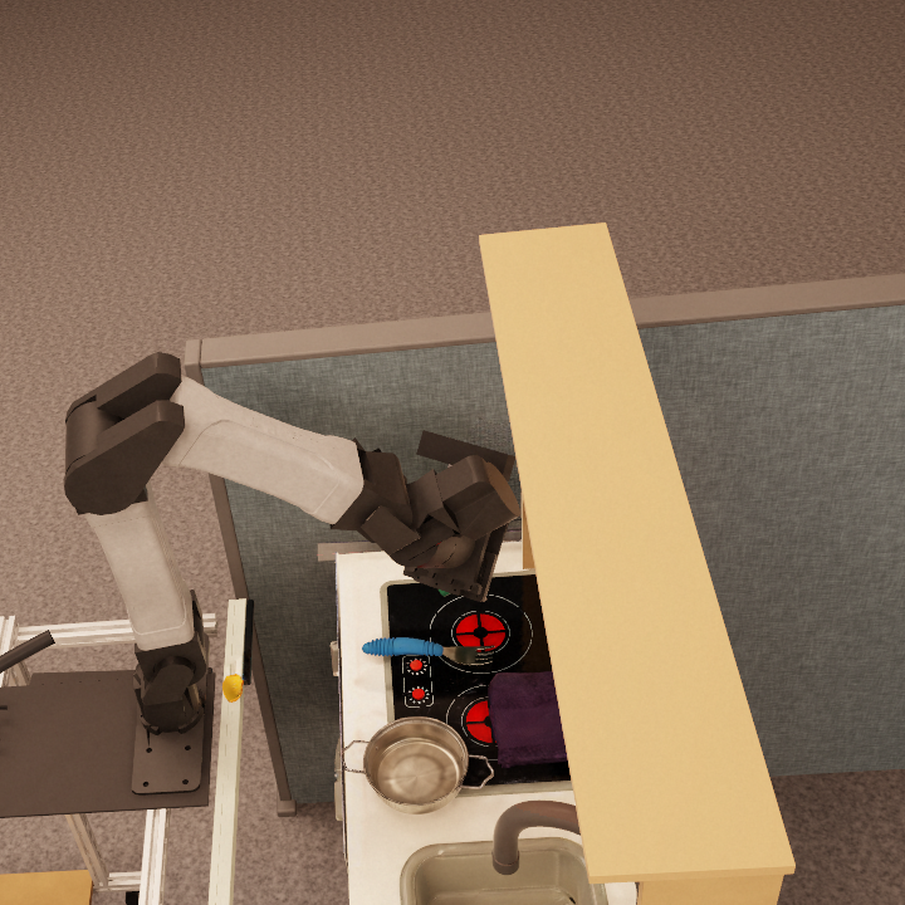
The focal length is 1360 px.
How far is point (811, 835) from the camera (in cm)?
192.4
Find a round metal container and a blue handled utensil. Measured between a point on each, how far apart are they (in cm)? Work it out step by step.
Round metal container: at (422, 756), depth ≈ 134.6 cm
Blue handled utensil: at (400, 642), depth ≈ 143.3 cm
Offset in the image plane ≈ 10.0 cm
Depth offset = 143.3 - 134.6 = 8.7 cm
Distance = √(offset in the image plane² + depth offset²) = √(10.0² + 8.7²) = 13.3 cm
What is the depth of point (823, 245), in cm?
289.2
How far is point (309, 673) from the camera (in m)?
1.845
